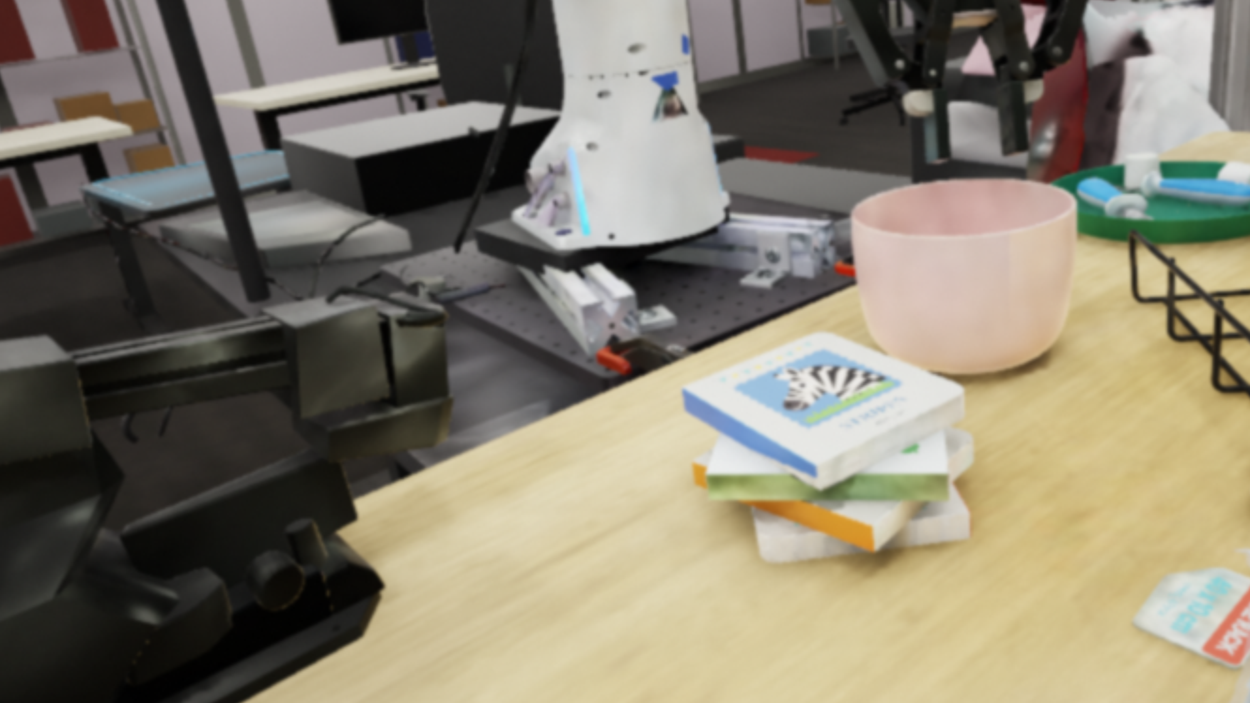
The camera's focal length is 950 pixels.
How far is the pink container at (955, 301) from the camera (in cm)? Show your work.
True size ≈ 11.7 cm
Edge pixels: (857, 276), (1072, 276)
Apparent size = 1072 − 857 = 215 px
Depth = focal length × true size ÷ apparent size = 950 × 11.7 ÷ 215 = 51.7 cm
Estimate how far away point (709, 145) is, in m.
0.845
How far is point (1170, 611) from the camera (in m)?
0.341
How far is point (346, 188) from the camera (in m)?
1.331
